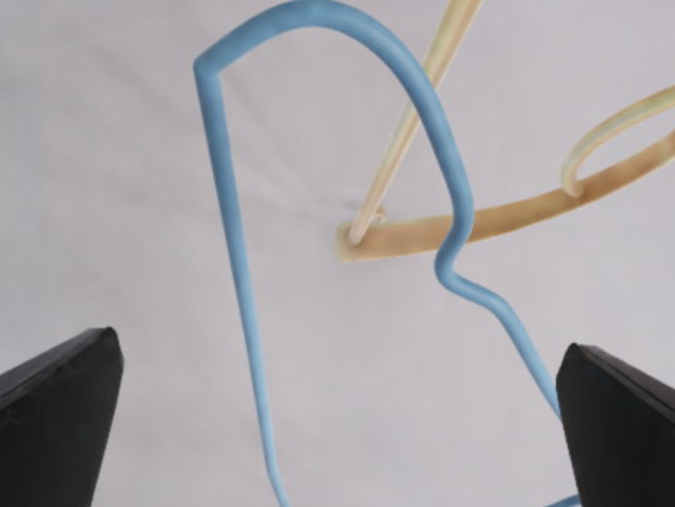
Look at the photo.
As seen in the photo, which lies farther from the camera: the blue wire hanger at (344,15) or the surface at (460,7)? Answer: The surface at (460,7).
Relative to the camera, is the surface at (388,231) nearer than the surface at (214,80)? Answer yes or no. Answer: No.
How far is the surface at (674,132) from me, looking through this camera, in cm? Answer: Approx. 29.4 cm.
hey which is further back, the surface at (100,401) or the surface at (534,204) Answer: The surface at (534,204).
